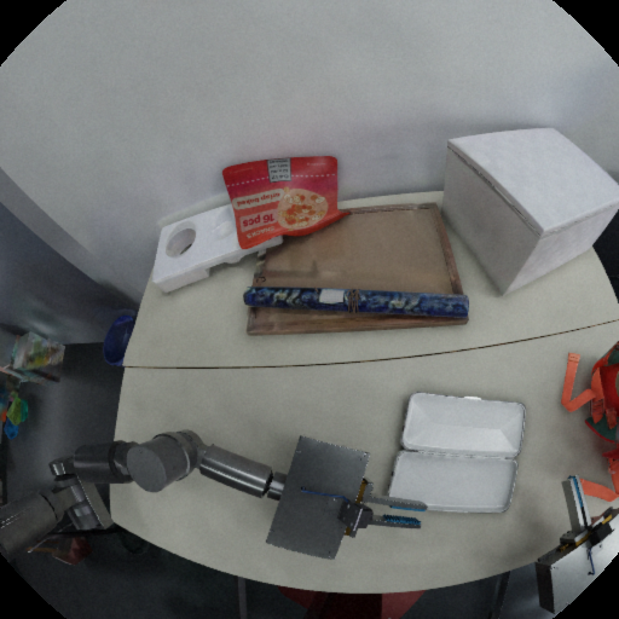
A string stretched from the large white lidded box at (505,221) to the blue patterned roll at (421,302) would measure 0.191 m.
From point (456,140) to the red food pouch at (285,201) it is 0.351 m.
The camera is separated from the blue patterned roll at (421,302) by 0.392 m.
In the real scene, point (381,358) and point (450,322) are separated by 0.131 m, point to point.
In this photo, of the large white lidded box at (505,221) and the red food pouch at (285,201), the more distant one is the red food pouch.
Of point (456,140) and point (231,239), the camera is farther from point (231,239).
